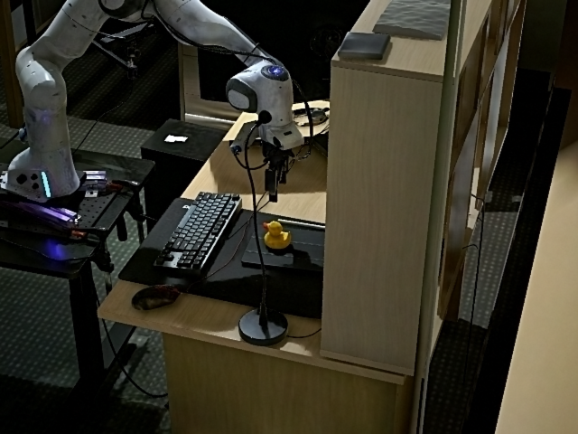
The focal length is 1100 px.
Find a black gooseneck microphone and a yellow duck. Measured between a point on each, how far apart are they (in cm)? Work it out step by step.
Black gooseneck microphone: at (256, 325), depth ≈ 265.2 cm
Yellow duck: at (280, 241), depth ≈ 290.6 cm
Offset across the image ≈ 20.4 cm
Depth offset = 290.6 − 265.2 = 25.4 cm
Distance = √(offset across the image² + depth offset²) = √(20.4² + 25.4²) = 32.6 cm
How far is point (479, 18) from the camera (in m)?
2.334
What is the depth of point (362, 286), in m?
2.447
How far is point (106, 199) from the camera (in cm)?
317.4
